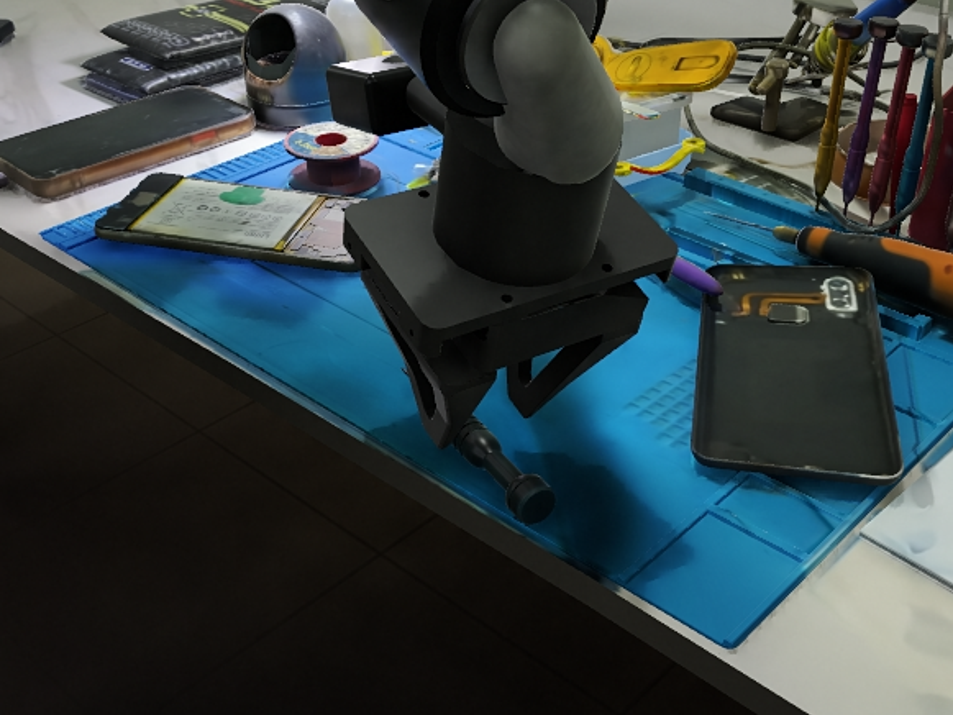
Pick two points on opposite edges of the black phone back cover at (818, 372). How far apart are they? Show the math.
True size ≈ 8.5 cm
Edges: (697, 363), (888, 378)
Size in the image = √((888 - 697)² + (378 - 363)²) = 192 px
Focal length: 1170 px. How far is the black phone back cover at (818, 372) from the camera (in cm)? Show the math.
Distance = focal length · true size / size in the image = 1170 · 8.5 / 192 = 51.8 cm
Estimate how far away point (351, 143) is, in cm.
69.2
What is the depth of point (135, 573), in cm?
143.1
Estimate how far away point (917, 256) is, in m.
0.577
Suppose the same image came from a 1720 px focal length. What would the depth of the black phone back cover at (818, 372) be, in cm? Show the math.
Distance = focal length · true size / size in the image = 1720 · 8.5 / 192 = 76.1 cm
